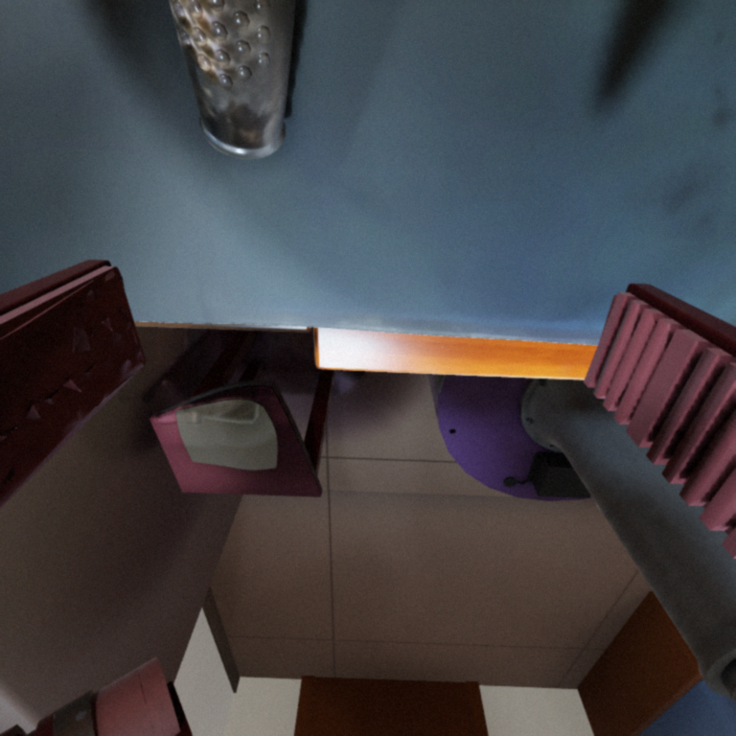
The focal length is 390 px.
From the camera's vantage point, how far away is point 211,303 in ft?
0.506

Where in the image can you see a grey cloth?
(210, 441)

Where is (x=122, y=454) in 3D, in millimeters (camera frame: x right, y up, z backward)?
(-390, -137, -611)

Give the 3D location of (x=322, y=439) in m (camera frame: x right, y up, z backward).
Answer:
(-0.095, -0.149, -0.802)

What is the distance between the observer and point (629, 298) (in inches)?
2.77

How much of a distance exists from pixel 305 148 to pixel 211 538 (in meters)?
1.093

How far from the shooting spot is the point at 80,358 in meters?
0.063

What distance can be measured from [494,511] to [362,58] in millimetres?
1428

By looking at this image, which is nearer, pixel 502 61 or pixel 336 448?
pixel 502 61

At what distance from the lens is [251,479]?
68.3cm

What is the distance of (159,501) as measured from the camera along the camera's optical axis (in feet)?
2.409

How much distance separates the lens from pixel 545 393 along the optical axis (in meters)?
0.673

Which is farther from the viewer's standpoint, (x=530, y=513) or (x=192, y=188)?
(x=530, y=513)

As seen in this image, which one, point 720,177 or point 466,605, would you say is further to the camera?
point 466,605

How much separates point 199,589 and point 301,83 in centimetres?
111.7

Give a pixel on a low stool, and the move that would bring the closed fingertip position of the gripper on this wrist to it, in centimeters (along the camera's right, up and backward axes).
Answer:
[303,457], offset (-11.0, -16.0, -57.4)

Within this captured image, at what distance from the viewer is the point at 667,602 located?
0.420 m

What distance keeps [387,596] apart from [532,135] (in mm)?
1838

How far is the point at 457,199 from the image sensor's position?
13.3cm
